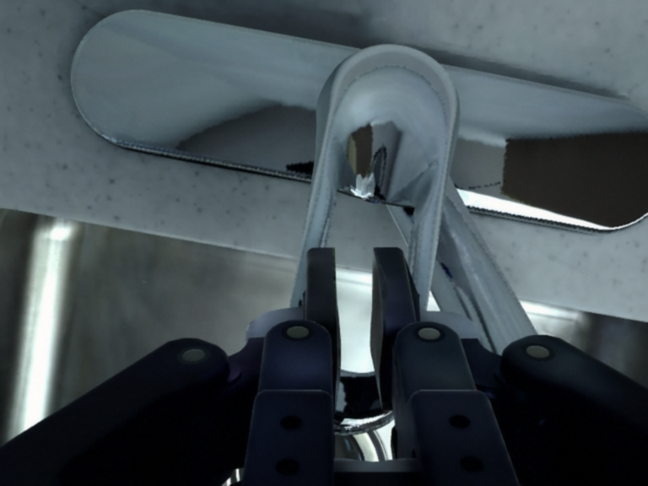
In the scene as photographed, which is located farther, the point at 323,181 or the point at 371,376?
the point at 323,181

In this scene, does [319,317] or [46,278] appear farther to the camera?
[46,278]

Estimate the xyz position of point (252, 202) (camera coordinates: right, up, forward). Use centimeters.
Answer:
(-3.1, 1.8, 33.0)

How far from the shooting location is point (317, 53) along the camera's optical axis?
1.005ft

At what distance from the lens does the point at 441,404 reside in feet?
0.369

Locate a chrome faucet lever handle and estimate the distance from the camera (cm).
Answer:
(404,105), 22.1 cm

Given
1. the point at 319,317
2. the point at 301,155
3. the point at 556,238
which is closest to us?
the point at 319,317

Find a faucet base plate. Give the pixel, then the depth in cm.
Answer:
(159, 93), 31.2 cm

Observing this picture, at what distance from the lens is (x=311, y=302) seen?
0.153 m

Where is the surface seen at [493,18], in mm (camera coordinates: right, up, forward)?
(72, 95, 322)

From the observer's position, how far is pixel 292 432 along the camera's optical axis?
10.7 centimetres

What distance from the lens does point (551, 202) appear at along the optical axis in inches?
12.38

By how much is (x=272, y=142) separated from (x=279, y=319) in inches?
6.62

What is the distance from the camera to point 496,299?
247 mm

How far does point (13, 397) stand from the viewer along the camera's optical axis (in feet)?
1.578

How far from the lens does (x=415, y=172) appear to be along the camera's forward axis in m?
0.220

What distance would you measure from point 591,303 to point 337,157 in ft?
0.561

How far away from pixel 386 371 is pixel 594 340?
0.371m
